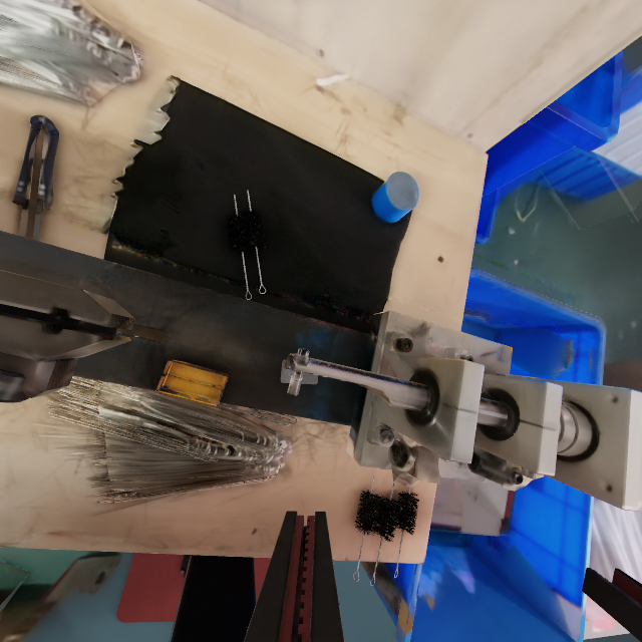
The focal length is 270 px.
how about the blue thread snips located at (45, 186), up or down from the gripper's centerline in the gripper cam? Tell me briefly.
Nudge it up.
What's the fingertip-to-target distance if the target is the black brush located at (389, 505)? A rough figure will do. Answer in a sentence.
The fingertips are 27 centimeters from the black brush located at (389, 505).
Fingertips to the small yellow trough: how far? A rough figure will do. Tell me briefly.
17 centimeters away.
